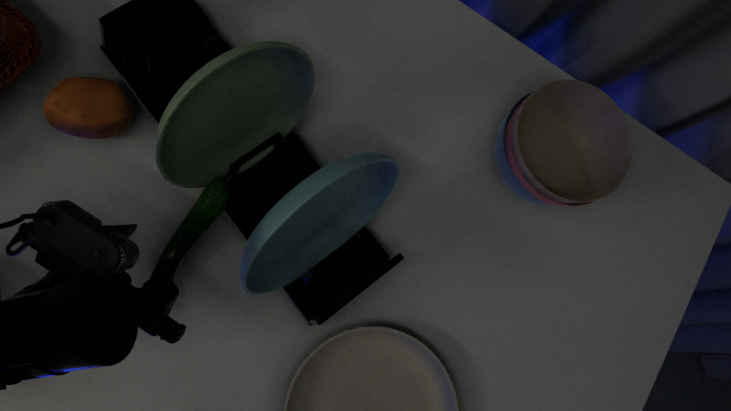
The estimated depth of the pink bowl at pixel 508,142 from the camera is 773 mm.
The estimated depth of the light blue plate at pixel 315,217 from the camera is 710 mm.
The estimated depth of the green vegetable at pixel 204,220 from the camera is 724 mm.
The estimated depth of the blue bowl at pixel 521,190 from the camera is 792 mm.
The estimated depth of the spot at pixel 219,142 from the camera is 733 mm.
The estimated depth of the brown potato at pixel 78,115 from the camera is 695 mm.
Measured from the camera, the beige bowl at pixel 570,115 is 837 mm away.
